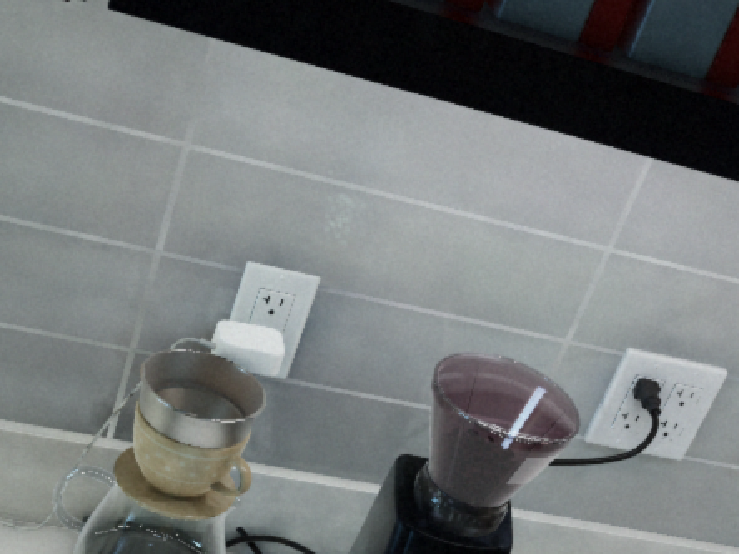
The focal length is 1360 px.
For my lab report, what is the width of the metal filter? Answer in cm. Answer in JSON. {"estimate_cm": 10.0}
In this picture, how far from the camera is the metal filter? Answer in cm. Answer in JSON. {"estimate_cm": 121.2}
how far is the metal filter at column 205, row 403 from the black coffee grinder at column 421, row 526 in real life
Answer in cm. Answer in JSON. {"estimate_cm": 22.8}
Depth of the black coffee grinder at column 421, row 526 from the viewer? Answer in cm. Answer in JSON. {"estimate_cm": 114.9}
